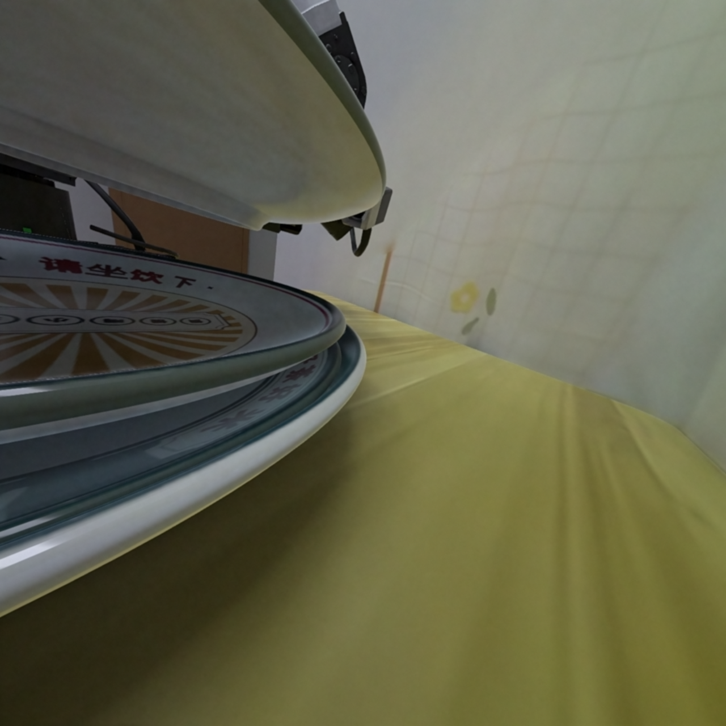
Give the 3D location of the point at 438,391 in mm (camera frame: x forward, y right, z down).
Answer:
(181, 58, 22)

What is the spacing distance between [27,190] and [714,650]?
0.47m

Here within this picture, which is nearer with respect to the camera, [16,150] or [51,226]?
[16,150]

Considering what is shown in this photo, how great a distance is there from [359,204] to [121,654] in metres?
0.13

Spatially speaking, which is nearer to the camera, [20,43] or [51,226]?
[20,43]

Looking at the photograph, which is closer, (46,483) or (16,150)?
(46,483)

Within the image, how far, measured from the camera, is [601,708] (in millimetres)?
48

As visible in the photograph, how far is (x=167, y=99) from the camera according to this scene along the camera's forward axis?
39 mm

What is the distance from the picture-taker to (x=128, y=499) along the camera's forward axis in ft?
0.08

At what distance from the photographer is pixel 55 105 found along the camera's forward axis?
0.04 meters

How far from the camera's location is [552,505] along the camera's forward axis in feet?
0.32

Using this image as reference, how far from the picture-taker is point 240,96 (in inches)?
1.55

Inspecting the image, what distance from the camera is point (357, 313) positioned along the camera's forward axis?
42.1 centimetres

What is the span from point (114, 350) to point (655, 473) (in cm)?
27.0

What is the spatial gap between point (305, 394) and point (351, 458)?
0.159 feet

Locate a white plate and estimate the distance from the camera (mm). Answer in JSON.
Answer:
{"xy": [187, 329], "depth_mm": 101}

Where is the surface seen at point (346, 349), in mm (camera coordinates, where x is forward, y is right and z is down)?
(100, -7, -6)

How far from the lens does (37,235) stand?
0.403 ft
